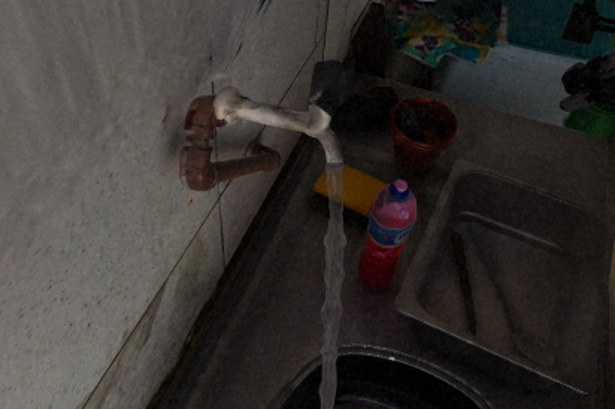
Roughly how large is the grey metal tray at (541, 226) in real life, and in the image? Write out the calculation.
True size ≈ 26.6 cm
Edge pixels: (418, 245), (604, 314)
Size in pixels = √((604 − 418)² + (314 − 245)²) = 198 px
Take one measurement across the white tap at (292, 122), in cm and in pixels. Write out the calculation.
True size ≈ 11.8 cm
Edge pixels: (218, 91), (340, 143)
Size in pixels = √((340 − 218)² + (143 − 91)²) = 133 px
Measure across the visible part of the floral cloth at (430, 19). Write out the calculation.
True size ≈ 28.5 cm
Edge pixels: (388, 1), (495, 46)
Size in pixels = √((495 − 388)² + (46 − 1)²) = 116 px
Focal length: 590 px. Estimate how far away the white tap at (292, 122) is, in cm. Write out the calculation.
Distance = focal length × true size / size in pixels = 590 × 11.8 / 133 = 52.3 cm
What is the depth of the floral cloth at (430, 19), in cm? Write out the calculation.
Distance = focal length × true size / size in pixels = 590 × 28.5 / 116 = 145.0 cm
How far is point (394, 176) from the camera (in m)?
1.09
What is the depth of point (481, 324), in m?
0.90
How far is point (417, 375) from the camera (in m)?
0.86
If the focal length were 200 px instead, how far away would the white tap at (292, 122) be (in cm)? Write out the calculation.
Distance = focal length × true size / size in pixels = 200 × 11.8 / 133 = 17.7 cm
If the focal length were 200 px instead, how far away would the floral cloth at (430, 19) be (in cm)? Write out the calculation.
Distance = focal length × true size / size in pixels = 200 × 28.5 / 116 = 49.1 cm
